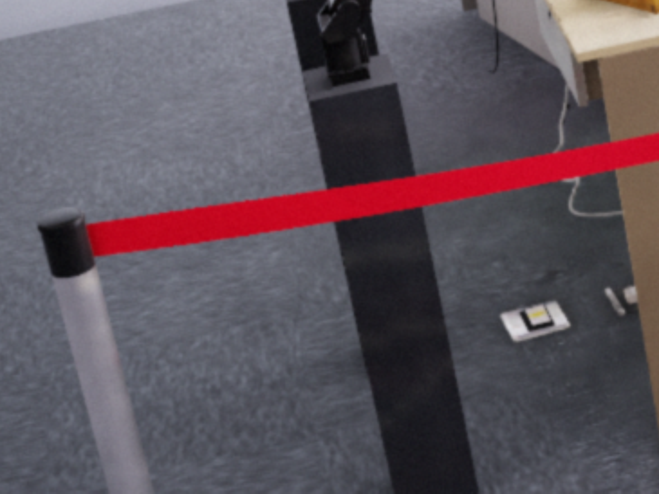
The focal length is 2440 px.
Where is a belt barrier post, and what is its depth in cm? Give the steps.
Position in the image: (74, 256)
Opposite edges: (74, 358), (117, 348)
Size in pixels = √((117 − 74)² + (358 − 348)²) = 44 px
Physical size ≈ 5.9 cm
Distance from the camera = focal length × physical size / size in pixels = 2440 × 5.9 / 44 = 327.2 cm
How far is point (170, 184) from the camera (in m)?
5.576
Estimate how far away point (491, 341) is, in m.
4.610
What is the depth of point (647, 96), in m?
3.889
